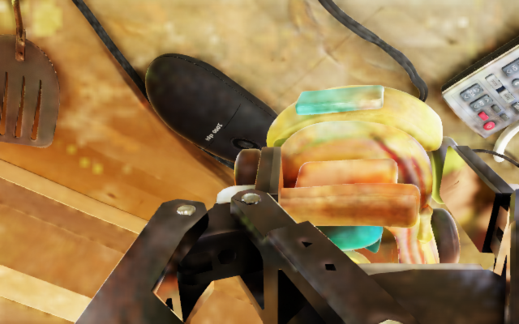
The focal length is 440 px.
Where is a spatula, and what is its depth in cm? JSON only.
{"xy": [26, 61], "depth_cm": 33.0}
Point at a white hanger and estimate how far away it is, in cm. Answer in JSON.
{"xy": [508, 132], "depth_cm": 31.6}
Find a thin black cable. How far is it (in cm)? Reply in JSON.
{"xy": [505, 157], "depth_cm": 32.7}
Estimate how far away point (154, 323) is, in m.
0.08
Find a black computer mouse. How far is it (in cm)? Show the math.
Location: (174, 81)
Edges: (186, 139), (228, 76)
Size in the image = √((228 − 186)² + (139 − 76)²) = 76 px
True size ≈ 5.6 cm
Distance from the camera = focal length × true size ÷ size in the image = 440 × 5.6 ÷ 76 = 32.4 cm
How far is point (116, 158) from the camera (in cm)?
39.5
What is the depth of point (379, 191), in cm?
13.4
